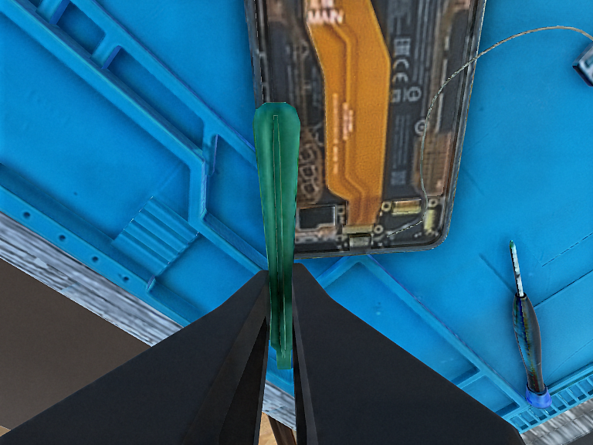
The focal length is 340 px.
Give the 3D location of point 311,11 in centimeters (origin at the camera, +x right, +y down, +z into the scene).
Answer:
(0.5, -6.7, 10.8)

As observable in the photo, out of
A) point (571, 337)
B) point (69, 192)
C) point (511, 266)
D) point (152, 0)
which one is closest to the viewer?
point (152, 0)

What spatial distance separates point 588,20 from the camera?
0.395 feet

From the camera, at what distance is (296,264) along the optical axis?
99mm

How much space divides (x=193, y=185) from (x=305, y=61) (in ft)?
0.201

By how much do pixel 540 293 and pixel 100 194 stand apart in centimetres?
21.6

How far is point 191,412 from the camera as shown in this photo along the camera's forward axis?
0.038m

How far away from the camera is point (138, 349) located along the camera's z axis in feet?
1.663

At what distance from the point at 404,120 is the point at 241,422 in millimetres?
109

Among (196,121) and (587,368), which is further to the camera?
(587,368)

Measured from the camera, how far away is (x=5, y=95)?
0.125m

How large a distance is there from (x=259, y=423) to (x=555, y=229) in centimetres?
15.7

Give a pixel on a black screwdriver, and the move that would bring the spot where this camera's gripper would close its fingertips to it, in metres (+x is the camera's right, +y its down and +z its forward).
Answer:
[524, 328], offset (0.120, 0.034, 0.065)

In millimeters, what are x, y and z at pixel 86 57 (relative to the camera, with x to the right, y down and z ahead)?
(-72, -56, 116)

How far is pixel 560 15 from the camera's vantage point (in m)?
0.120

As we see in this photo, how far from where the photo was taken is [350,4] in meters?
0.107

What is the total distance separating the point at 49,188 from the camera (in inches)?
5.57

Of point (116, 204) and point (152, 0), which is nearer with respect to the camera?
point (152, 0)
